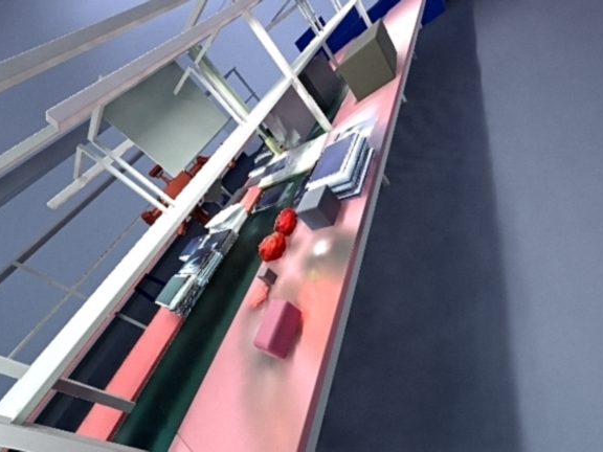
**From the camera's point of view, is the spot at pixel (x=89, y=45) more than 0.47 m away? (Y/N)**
Y

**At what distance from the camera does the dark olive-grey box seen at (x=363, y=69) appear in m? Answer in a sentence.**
The camera is 1.63 m from the dark olive-grey box seen at (x=363, y=69).

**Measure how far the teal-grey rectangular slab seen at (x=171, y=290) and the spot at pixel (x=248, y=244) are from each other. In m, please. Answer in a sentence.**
I get 0.52 m.

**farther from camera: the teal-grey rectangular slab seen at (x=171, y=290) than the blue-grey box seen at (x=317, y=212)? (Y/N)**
Y

